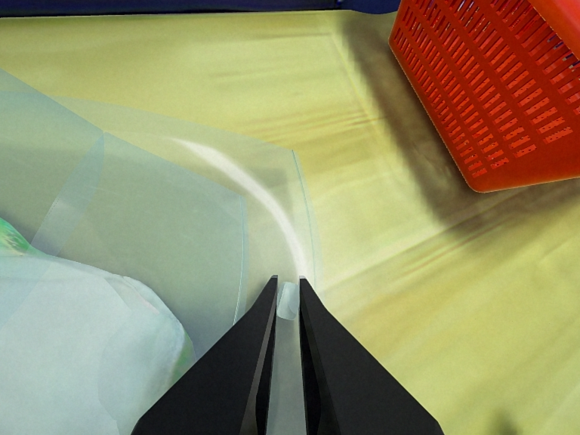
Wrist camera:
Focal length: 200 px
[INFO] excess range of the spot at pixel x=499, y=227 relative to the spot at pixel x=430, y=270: 1 in
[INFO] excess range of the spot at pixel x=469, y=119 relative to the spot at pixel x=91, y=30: 2 in
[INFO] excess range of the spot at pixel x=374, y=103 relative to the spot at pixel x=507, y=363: 2 in
